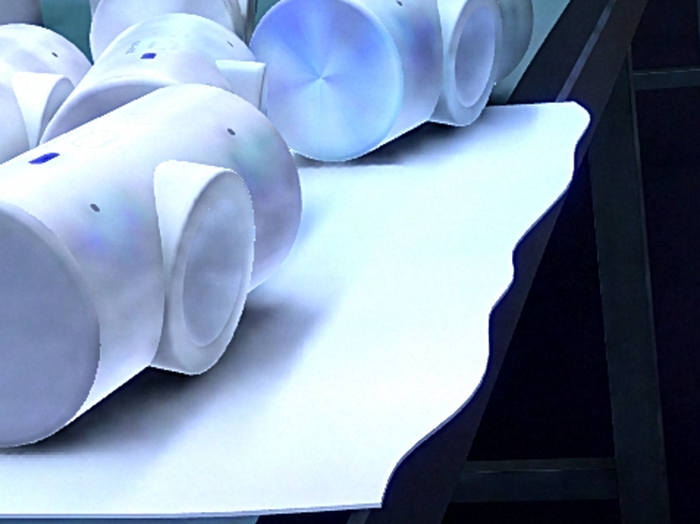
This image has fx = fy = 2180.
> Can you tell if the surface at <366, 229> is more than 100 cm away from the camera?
nope
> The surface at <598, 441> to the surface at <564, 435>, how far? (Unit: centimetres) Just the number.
4.7
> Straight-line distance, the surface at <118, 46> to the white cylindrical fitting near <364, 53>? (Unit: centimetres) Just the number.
7.5
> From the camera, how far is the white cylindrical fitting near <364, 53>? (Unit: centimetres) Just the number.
58.4
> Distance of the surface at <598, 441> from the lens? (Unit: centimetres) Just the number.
250.5
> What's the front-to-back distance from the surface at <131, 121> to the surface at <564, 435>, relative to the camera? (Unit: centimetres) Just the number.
210.2
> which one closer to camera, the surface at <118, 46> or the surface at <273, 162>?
surface at <273, 162>
